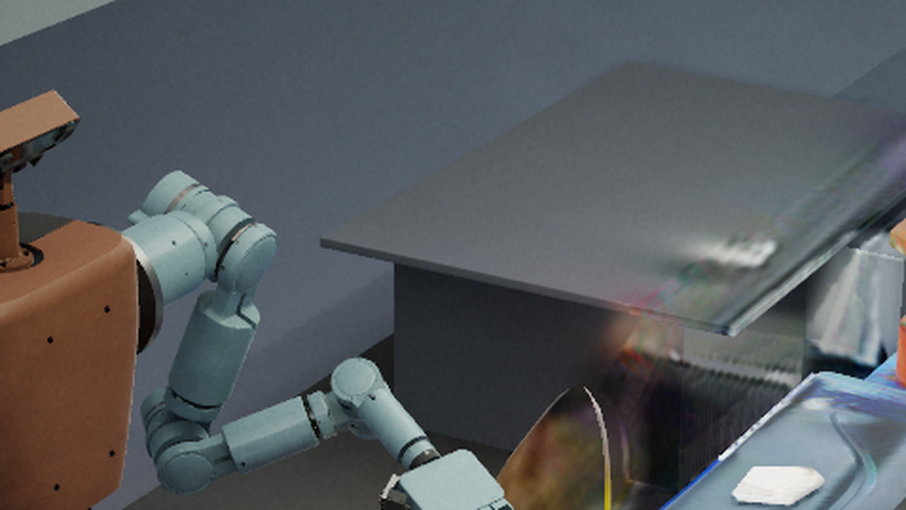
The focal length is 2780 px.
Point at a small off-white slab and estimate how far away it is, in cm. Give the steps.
Position in the image: (764, 486)
Edges: (737, 485), (820, 485)
Apparent span = 820 - 737 = 83 px
True span ≈ 9.3 cm
Distance = focal length × true span / apparent span = 2780 × 9.3 / 83 = 311.5 cm
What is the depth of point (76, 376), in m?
3.047
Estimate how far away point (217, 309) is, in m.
3.398
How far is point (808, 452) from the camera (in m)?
3.171
